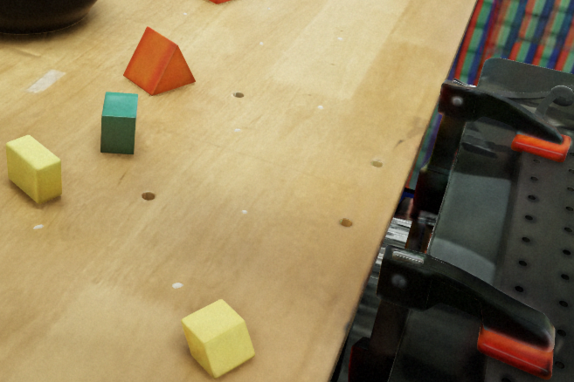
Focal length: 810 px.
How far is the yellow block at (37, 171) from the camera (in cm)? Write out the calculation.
Real span ≈ 4.7 cm
Endpoints: (6, 144), (61, 192)
Span in pixels = √((61 - 6)² + (192 - 144)²) = 73 px
Distance = focal length × real span / span in pixels = 810 × 4.7 / 73 = 52.2 cm
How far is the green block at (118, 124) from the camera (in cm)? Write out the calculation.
Real span ≈ 4.5 cm
Endpoints: (117, 153), (120, 92)
Span in pixels = √((120 - 117)² + (153 - 92)²) = 61 px
Distance = focal length × real span / span in pixels = 810 × 4.5 / 61 = 59.8 cm
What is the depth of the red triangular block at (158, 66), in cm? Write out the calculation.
Real span ≈ 5.2 cm
Endpoints: (134, 51), (187, 84)
Span in pixels = √((187 - 134)² + (84 - 51)²) = 62 px
Distance = focal length × real span / span in pixels = 810 × 5.2 / 62 = 67.9 cm
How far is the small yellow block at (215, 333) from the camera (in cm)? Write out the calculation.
Real span ≈ 3.5 cm
Endpoints: (202, 308), (234, 368)
Span in pixels = √((234 - 202)² + (368 - 308)²) = 68 px
Distance = focal length × real span / span in pixels = 810 × 3.5 / 68 = 41.7 cm
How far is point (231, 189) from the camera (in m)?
0.55
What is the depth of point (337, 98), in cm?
68.0
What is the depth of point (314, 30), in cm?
79.5
